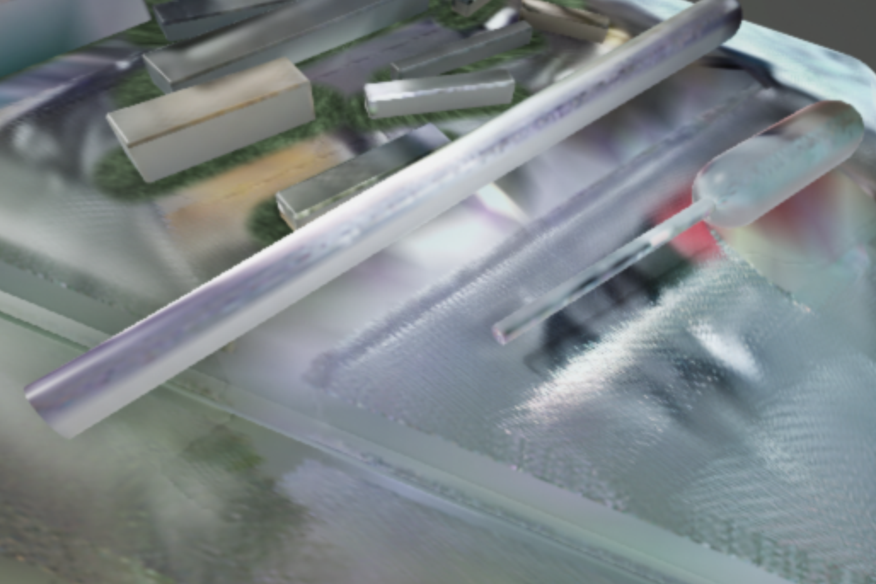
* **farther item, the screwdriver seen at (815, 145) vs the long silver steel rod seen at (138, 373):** the screwdriver
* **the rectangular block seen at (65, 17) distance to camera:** 18 centimeters
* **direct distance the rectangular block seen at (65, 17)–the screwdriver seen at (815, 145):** 26 centimeters
